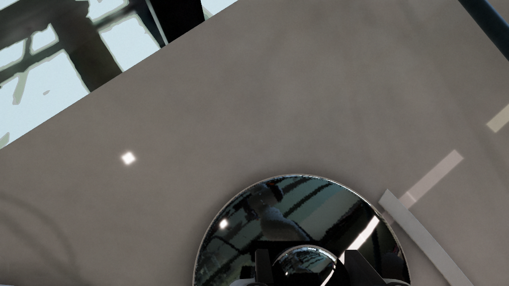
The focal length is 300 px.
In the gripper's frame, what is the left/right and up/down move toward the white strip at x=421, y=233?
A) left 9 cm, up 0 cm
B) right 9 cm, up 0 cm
B) right 9 cm, up 0 cm
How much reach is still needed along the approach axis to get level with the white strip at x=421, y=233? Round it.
4 cm.
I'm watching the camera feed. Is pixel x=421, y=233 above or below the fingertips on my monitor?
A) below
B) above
B) above
